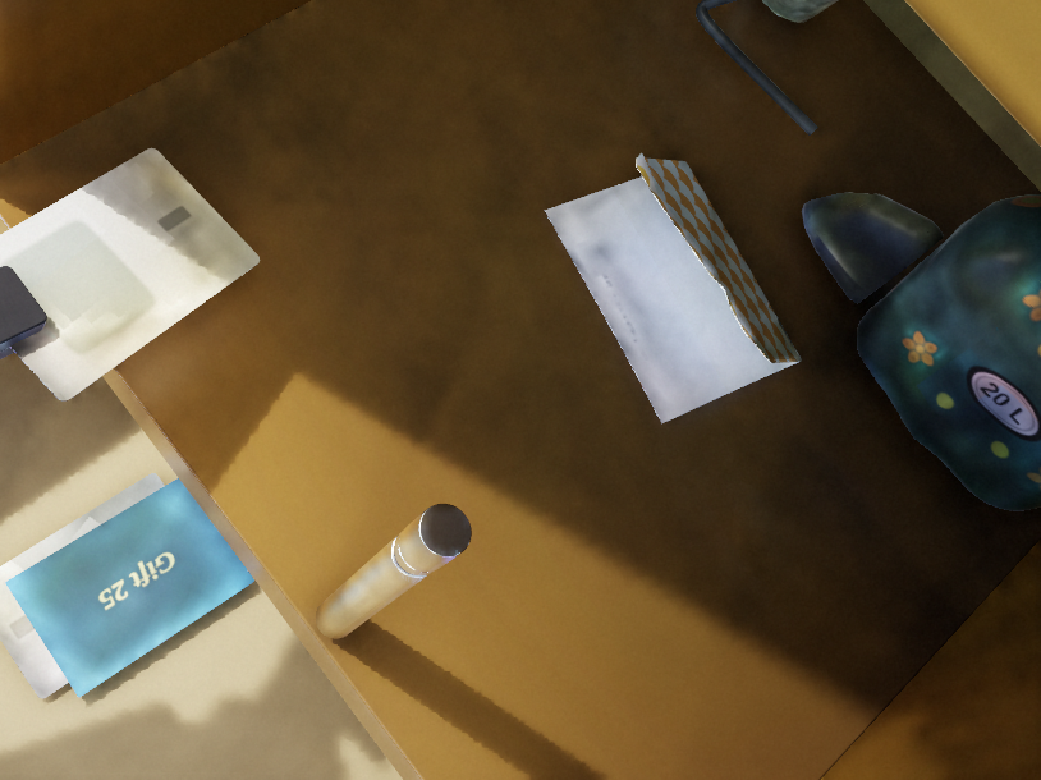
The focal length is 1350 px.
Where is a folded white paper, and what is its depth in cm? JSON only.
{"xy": [666, 279], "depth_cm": 51.9}
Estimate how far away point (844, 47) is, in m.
0.59
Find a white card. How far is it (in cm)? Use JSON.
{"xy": [148, 251], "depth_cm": 42.9}
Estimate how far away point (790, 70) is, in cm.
58.1
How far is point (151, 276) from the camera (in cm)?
42.4
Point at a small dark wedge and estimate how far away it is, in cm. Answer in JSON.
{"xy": [862, 266], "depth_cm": 52.0}
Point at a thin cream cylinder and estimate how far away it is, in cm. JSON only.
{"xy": [399, 570], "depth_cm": 34.8}
